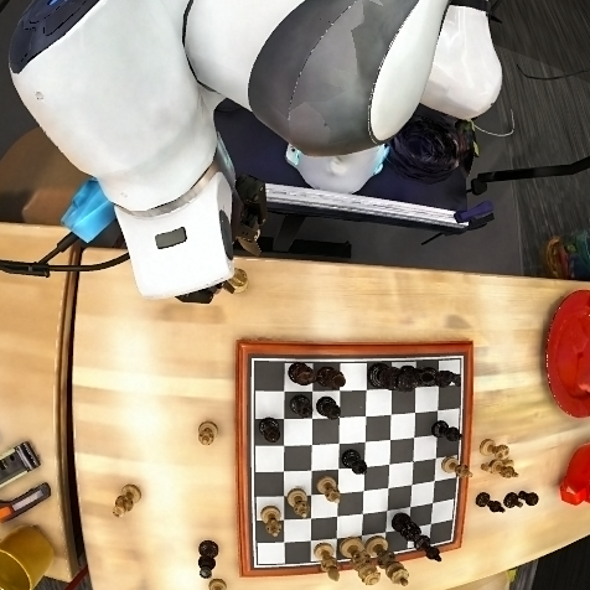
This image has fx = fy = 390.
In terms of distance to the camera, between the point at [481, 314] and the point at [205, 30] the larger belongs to the point at [481, 314].
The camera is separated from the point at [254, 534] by 49 cm.
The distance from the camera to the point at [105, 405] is 51 cm.
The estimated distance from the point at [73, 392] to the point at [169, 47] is 51 cm.
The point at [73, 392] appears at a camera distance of 50 cm.
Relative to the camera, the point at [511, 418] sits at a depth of 59 cm.
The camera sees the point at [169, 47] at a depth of 15 cm.
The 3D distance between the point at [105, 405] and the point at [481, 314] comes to 61 cm.
